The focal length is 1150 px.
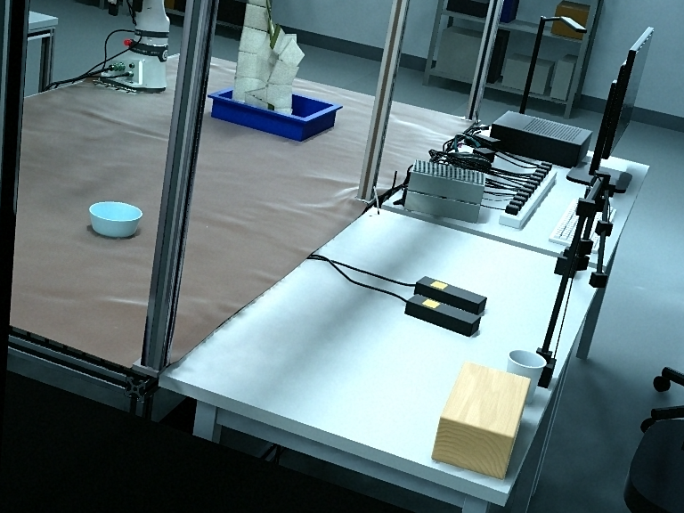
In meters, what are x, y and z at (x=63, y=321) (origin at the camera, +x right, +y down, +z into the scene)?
(-0.528, 0.124, 2.166)

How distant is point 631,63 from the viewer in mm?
3330

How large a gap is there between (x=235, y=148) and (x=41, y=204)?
0.807m

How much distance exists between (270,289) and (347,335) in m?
0.239

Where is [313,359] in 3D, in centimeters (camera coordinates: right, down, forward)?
(-5.6, 19.8, 220.7)

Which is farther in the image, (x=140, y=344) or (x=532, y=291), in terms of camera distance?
(x=532, y=291)

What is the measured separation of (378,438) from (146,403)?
43.8 cm

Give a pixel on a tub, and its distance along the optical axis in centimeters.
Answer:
(301, 127), 354.3 centimeters

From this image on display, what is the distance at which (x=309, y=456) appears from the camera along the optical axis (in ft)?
10.776

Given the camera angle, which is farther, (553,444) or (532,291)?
(553,444)

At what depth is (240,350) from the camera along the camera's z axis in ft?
7.188

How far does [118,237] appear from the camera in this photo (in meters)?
2.594

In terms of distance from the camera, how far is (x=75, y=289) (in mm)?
2308

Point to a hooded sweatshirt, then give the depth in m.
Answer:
[262, 72], 3.622 m

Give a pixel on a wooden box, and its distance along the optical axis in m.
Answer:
[488, 408], 1.957 m

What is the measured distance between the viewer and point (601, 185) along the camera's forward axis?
2.343m

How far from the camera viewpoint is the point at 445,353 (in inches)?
91.80

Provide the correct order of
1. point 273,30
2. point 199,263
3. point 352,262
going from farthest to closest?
point 273,30, point 352,262, point 199,263

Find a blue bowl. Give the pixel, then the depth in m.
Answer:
[109, 222], 2.562 m

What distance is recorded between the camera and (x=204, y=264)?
2544 millimetres

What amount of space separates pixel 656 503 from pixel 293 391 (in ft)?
2.867
